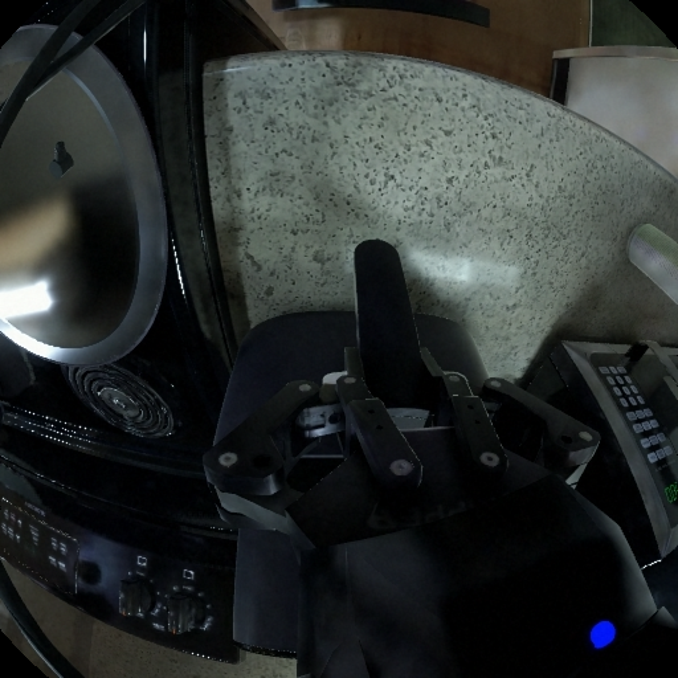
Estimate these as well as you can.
[request] The spot at column 221, row 638 is how far from the camera?
[reply] 9.0 inches
[request] the camera and the spot at column 429, row 229 less than 4 inches apart?
[reply] No
[request] How far does the camera sit from the spot at column 199, row 199?
[reply] 7.7 inches
[request] How far off is the spot at column 199, row 199 from the spot at column 566, row 244?
[reply] 12.9 inches
